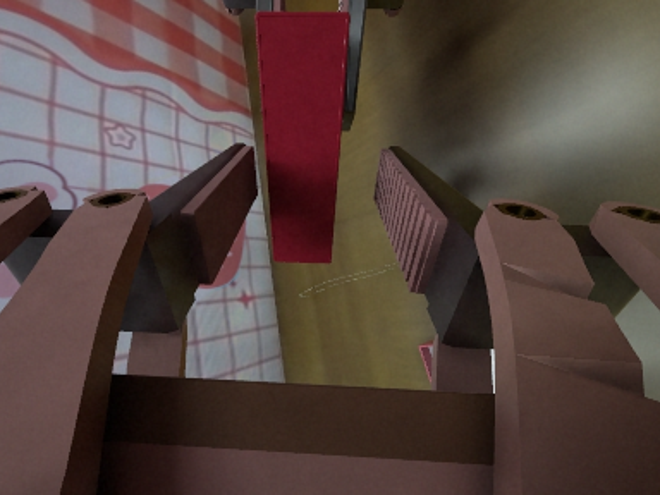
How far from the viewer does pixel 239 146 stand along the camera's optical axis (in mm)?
94

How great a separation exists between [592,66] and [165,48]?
0.417 meters

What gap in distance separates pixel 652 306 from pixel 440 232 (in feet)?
0.592

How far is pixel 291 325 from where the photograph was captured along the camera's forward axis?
1.158 feet

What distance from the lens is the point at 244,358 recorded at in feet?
1.056

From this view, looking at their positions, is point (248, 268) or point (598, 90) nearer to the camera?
point (598, 90)

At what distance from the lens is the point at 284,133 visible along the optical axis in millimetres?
86

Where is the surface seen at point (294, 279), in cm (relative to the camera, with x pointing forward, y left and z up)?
(35.0, 4.8, -4.1)

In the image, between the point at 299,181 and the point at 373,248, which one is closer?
the point at 299,181

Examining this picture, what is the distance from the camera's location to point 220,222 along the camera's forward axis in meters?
0.067

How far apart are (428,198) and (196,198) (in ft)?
0.168

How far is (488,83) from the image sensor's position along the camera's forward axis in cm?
21.0

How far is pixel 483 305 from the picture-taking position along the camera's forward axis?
1.94 inches

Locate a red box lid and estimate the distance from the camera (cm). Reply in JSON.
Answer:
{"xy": [305, 167], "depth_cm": 9.2}

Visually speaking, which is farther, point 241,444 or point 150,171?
point 150,171

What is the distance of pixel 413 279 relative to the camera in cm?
6.4

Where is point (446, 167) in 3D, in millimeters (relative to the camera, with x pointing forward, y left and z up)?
(229, -90, 64)

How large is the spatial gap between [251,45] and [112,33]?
0.203 meters
